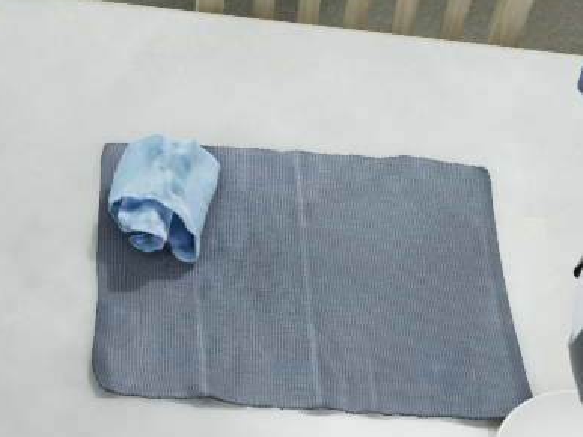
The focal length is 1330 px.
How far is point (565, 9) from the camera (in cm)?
280.5
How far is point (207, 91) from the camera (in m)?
1.539
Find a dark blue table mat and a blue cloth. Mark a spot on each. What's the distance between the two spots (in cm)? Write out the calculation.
Dark blue table mat: pixel (276, 291), depth ~ 135.8 cm
Blue cloth: pixel (167, 213), depth ~ 136.1 cm
Difference in the image plane ~ 13.7 cm
Depth difference = 136.1 - 135.8 = 0.3 cm
Total distance = sqrt(difference in the image plane**2 + depth difference**2) = sqrt(13.7**2 + 0.3**2) = 13.7 cm
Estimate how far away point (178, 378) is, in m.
1.285
